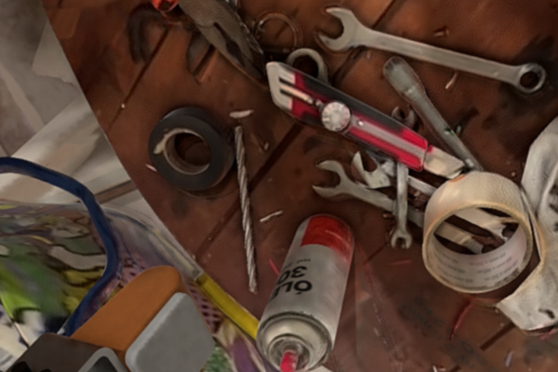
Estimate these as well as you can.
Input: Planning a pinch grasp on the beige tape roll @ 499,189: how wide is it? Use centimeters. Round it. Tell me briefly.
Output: Around 8 centimeters, I'd say.
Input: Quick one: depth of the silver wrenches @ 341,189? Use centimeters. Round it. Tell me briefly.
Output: About 52 centimeters.
